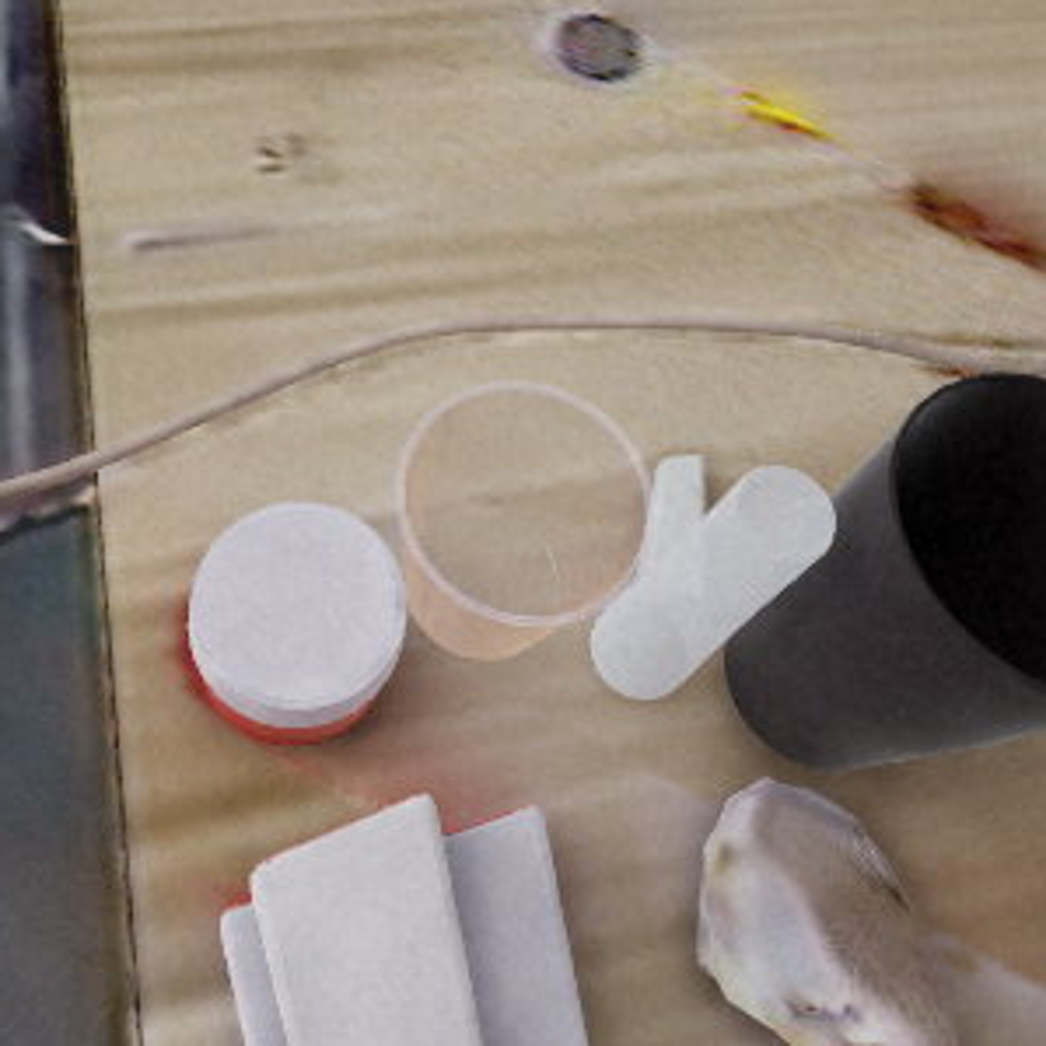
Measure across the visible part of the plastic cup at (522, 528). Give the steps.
True size: about 7.6 cm
Edges: (455, 395), (569, 622)
Apparent size = sqrt((569 - 455)^2 + (622 - 395)^2) = 254 px
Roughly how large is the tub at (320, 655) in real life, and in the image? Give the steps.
True size: about 7.4 cm
Edges: (297, 503), (297, 745)
Apparent size = 745 - 503 = 242 px
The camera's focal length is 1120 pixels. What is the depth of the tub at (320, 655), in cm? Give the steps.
Depth = focal length * true size / apparent size = 1120 * 7.4 / 242 = 34.2 cm
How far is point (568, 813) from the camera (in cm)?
35.8
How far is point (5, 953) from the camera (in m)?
0.317
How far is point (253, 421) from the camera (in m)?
0.409
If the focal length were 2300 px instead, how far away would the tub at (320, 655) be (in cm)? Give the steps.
Depth = focal length * true size / apparent size = 2300 * 7.4 / 242 = 70.3 cm
